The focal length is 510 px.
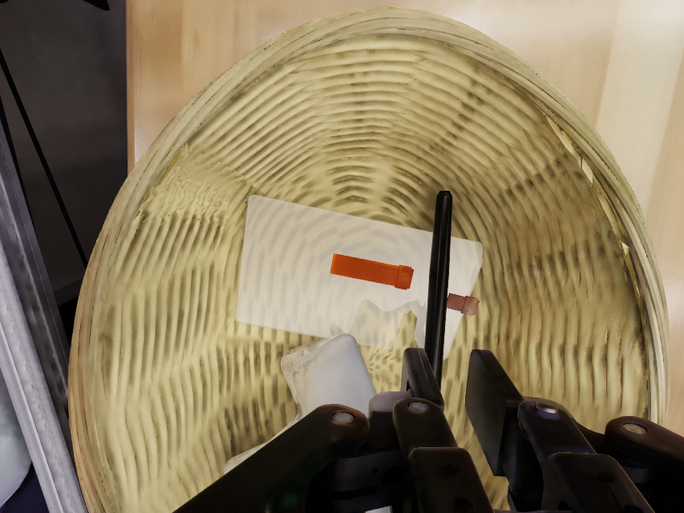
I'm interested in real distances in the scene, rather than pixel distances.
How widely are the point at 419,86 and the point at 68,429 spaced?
12.40 inches

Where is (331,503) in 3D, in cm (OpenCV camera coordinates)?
(-0.2, 5.5, 11.4)

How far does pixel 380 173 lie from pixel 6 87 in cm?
121.1

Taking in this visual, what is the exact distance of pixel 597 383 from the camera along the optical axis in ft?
0.520

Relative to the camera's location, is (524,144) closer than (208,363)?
Yes

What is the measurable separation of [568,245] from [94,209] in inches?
46.53

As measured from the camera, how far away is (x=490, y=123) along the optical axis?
0.149 meters

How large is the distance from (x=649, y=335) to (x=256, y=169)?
130mm

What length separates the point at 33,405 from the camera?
32.8 centimetres

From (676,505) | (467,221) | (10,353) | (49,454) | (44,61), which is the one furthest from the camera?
(44,61)

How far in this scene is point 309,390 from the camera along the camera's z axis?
183 mm

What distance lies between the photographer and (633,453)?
0.109 m

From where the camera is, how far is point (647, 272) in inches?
5.39

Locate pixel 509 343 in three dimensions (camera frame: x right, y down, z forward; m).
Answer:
(0.064, 0.033, 0.191)

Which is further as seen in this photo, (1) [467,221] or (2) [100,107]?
(2) [100,107]

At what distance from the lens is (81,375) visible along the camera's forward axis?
0.481 ft

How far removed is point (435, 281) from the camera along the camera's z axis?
0.606 ft

